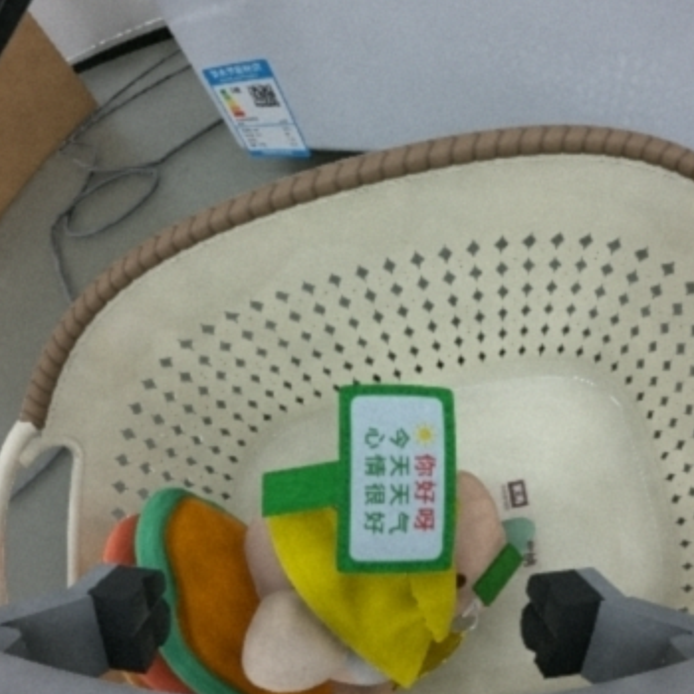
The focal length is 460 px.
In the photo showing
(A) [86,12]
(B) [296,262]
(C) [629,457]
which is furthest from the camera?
(A) [86,12]

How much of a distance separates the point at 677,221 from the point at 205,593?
211 mm

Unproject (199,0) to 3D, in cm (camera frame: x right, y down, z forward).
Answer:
(-10.0, -25.1, 25.0)

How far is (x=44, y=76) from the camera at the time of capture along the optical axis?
2.075 ft

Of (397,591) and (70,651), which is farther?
(397,591)

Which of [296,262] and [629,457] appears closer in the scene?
[296,262]

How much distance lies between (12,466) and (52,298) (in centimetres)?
38.6

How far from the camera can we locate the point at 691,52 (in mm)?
155

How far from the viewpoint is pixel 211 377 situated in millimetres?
227

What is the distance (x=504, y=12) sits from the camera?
19.5 centimetres

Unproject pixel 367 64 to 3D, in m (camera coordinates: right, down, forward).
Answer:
(0.014, -0.190, 0.266)

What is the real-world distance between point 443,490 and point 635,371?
15.8 cm

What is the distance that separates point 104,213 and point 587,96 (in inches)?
20.33

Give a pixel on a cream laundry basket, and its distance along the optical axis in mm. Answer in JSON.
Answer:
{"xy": [564, 437], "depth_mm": 233}

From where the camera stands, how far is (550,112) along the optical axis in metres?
0.240

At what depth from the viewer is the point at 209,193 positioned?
0.441 metres

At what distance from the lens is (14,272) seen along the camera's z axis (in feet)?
1.682

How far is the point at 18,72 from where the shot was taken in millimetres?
582
